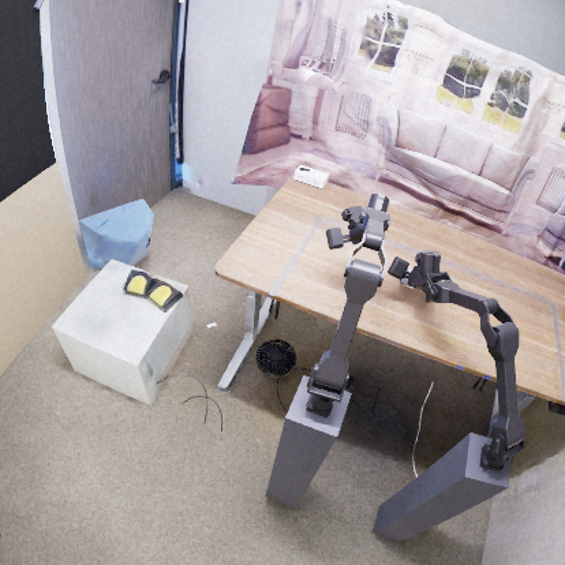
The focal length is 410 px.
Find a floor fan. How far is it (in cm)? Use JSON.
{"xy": [277, 356], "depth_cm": 201.9}
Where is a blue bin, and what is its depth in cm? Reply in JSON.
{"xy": [131, 229], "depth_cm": 193.5}
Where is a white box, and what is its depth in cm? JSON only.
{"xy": [145, 337], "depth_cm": 160.8}
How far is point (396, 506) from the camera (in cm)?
138.6
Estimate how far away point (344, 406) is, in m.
1.03
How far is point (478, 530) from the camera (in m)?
1.59
